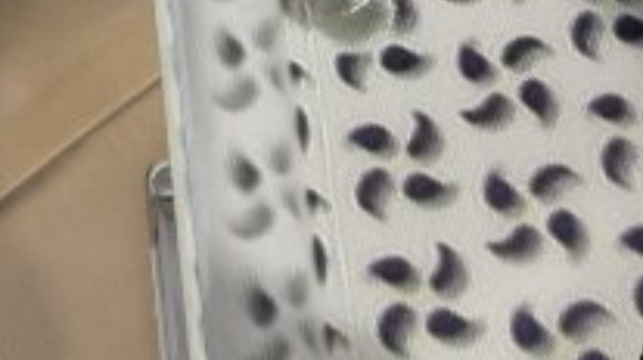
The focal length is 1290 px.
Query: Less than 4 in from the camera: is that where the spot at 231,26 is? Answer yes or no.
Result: no
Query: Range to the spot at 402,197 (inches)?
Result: approx. 9.4 in
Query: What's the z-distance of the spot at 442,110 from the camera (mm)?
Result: approx. 245 mm
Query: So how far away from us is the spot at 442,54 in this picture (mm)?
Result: approx. 248 mm
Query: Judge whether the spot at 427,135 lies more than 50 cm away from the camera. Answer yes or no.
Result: no
